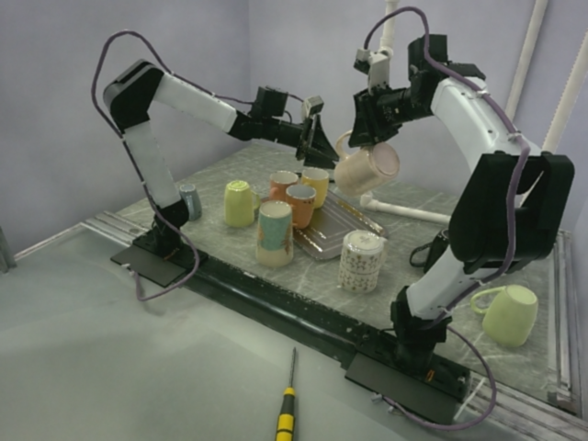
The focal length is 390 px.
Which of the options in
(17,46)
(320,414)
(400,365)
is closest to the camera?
(320,414)

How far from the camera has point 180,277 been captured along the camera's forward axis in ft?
2.892

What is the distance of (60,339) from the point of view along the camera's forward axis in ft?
2.393

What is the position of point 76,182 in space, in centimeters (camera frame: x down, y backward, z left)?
(-10.2, -103.2, 58.2)

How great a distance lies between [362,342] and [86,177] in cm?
84.3

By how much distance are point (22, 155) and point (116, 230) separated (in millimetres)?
272

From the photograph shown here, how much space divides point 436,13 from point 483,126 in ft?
2.753

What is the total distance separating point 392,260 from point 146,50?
0.911 metres

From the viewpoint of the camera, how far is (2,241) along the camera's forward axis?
847 millimetres

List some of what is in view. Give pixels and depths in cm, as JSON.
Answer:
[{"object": "light green mug", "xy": [516, 318], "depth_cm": 72.7}, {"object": "yellow green faceted mug", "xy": [241, 197], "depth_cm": 103.0}, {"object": "coral red mug", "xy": [304, 199], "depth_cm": 101.4}, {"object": "pale pink mug", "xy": [371, 171], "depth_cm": 74.3}, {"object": "white patterned mug", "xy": [360, 277], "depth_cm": 84.2}]

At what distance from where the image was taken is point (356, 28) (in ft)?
4.048

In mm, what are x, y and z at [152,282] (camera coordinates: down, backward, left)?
(139, -866, 319)

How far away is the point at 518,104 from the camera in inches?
43.15

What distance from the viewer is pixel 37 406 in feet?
2.035

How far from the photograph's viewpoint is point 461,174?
1.263m

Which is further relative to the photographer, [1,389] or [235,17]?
[235,17]

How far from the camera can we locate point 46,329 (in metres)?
0.748
